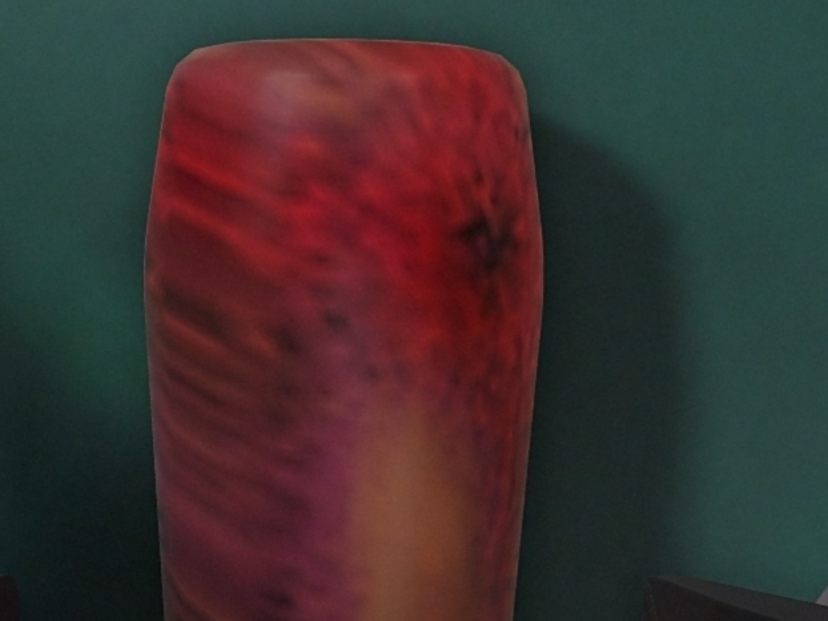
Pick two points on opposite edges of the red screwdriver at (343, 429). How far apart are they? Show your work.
True size ≈ 2.6 cm
Endpoints: (153, 429), (530, 429)
Apparent size = 530 - 153 = 377 px
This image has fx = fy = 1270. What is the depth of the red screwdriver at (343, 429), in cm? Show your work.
Distance from the camera = focal length × true size / apparent size = 1270 × 2.6 / 377 = 8.8 cm
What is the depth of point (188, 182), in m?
0.085
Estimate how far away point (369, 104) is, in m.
0.081
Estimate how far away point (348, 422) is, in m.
0.080
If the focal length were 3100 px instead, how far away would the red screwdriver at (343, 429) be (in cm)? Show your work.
Distance from the camera = focal length × true size / apparent size = 3100 × 2.6 / 377 = 21.4 cm
